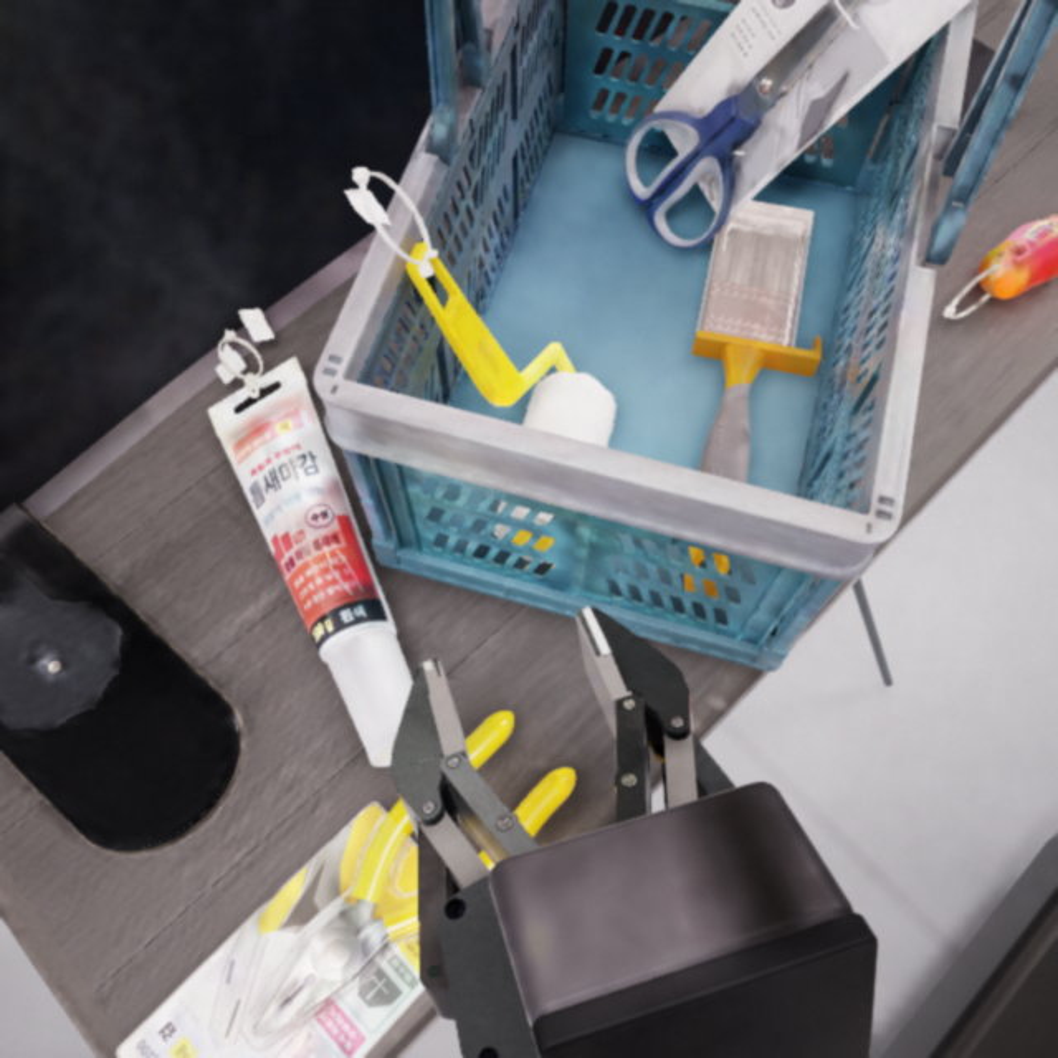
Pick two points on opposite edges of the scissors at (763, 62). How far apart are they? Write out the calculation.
Actual span ≈ 7.4 cm
Edges: (725, 21), (826, 130)
Span in pixels = sqrt((826 - 725)^2 + (130 - 21)^2) = 149 px
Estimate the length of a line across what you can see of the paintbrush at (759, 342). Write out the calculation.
Actual span ≈ 6.3 cm
Edges: (697, 330), (821, 355)
Span in pixels = sqrt((821 - 697)^2 + (355 - 330)^2) = 126 px
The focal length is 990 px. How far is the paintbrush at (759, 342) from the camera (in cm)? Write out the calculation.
Distance from the camera = focal length * actual span / span in pixels = 990 * 6.3 / 126 = 49.5 cm
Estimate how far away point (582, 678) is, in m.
0.450
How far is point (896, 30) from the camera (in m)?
0.419
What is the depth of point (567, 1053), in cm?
11.2
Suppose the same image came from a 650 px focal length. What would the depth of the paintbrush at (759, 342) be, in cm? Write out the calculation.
Distance from the camera = focal length * actual span / span in pixels = 650 * 6.3 / 126 = 32.5 cm
